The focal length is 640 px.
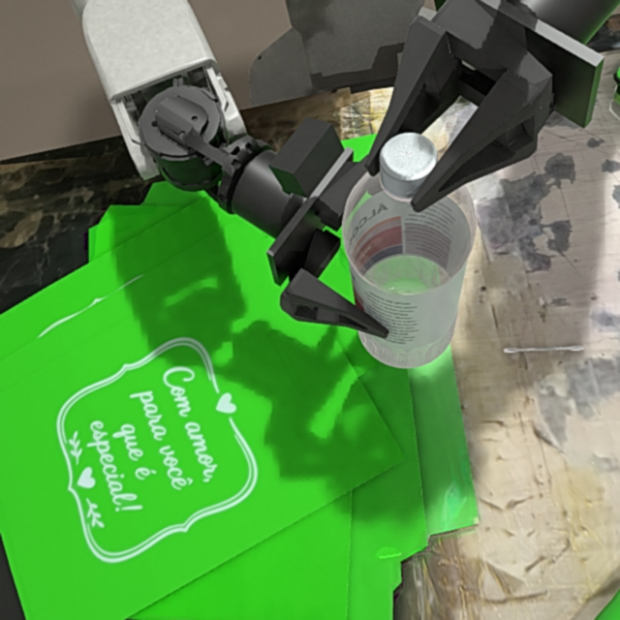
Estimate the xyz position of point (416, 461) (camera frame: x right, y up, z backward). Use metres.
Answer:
(0.102, -0.145, -0.609)

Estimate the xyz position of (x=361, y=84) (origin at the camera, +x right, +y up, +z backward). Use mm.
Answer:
(82, 355, -1005)

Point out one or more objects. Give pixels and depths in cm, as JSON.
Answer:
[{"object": "green plastic bag", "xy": [27, 329], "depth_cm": 75.6}]

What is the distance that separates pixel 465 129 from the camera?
1.043 ft

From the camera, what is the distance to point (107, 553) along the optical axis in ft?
2.088

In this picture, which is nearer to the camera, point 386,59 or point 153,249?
point 153,249

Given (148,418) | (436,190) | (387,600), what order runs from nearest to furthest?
(436,190), (387,600), (148,418)

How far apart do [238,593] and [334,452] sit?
0.520 ft

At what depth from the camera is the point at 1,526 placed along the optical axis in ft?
2.208

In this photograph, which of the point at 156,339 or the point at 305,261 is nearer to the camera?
the point at 305,261

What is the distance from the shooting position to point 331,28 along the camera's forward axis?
2.871ft

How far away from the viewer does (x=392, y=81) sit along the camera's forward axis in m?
1.005

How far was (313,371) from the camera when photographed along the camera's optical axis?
25.94 inches

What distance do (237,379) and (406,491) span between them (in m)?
0.207

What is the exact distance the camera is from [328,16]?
0.856m

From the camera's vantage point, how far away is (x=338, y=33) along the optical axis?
884 millimetres

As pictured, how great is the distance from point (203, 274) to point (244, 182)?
270 millimetres

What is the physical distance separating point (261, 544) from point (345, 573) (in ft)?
0.279
